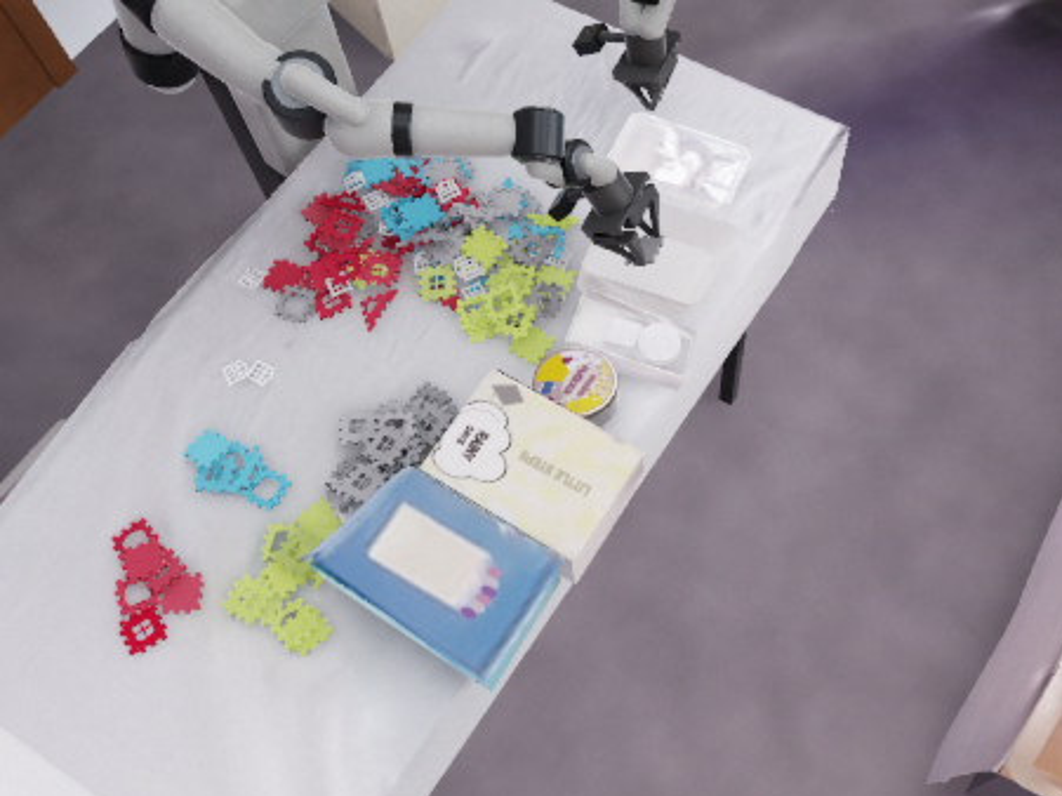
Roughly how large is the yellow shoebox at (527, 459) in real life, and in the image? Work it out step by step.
Real size ~ 23.7 cm
Opposite edges: (460, 412), (614, 522)
Size in the image = sqrt((614 - 460)**2 + (522 - 412)**2) = 189 px
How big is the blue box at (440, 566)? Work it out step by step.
Real size ~ 25.2 cm
Opposite edges: (357, 511), (531, 627)
Size in the image = sqrt((531 - 357)**2 + (627 - 511)**2) = 209 px
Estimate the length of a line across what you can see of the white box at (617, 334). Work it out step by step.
Real size ~ 17.4 cm
Opposite edges: (574, 317), (689, 364)
Size in the image = sqrt((689 - 574)**2 + (364 - 317)**2) = 124 px
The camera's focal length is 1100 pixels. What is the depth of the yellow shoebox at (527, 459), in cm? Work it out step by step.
Distance = focal length * real size / size in the image = 1100 * 23.7 / 189 = 137.9 cm
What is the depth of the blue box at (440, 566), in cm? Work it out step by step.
Distance = focal length * real size / size in the image = 1100 * 25.2 / 209 = 132.6 cm
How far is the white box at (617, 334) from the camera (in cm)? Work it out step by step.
Distance = focal length * real size / size in the image = 1100 * 17.4 / 124 = 154.4 cm
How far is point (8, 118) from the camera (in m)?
2.690
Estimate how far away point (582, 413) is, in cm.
141.5
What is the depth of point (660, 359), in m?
1.460
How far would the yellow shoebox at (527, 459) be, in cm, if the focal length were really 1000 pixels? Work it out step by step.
Distance = focal length * real size / size in the image = 1000 * 23.7 / 189 = 125.4 cm
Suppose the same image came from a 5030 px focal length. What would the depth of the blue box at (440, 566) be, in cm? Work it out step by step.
Distance = focal length * real size / size in the image = 5030 * 25.2 / 209 = 606.5 cm
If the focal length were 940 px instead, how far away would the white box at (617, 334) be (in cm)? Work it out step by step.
Distance = focal length * real size / size in the image = 940 * 17.4 / 124 = 131.9 cm
